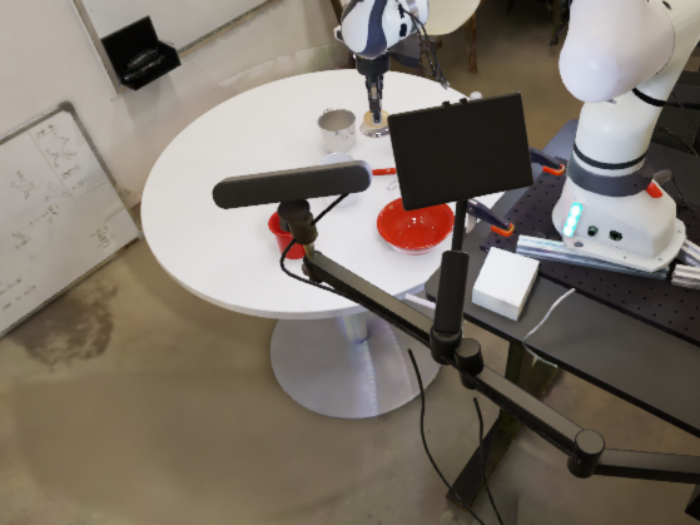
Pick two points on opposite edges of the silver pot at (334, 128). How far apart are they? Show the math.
Physical span ≈ 8.6 cm
Opposite edges: (320, 131), (355, 128)
Apparent span = √((355 − 320)² + (131 − 128)²) = 35 px
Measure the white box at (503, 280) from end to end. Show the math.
Physical span ≈ 8.8 cm
Opposite edges: (481, 271), (529, 291)
Apparent span = √((529 − 481)² + (291 − 271)²) = 52 px
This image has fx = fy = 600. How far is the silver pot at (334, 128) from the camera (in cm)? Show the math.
Distance from the camera = focal length × physical span ÷ apparent span = 600 × 8.6 ÷ 35 = 147.4 cm
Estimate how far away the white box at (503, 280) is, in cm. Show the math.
Distance from the camera = focal length × physical span ÷ apparent span = 600 × 8.8 ÷ 52 = 101.5 cm
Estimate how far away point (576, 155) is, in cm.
97.2
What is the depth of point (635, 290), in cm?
101.3
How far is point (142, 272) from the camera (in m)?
2.37
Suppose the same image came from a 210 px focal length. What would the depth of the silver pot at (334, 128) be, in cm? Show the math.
Distance from the camera = focal length × physical span ÷ apparent span = 210 × 8.6 ÷ 35 = 51.6 cm
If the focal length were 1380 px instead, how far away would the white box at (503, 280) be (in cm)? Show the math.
Distance from the camera = focal length × physical span ÷ apparent span = 1380 × 8.8 ÷ 52 = 233.5 cm
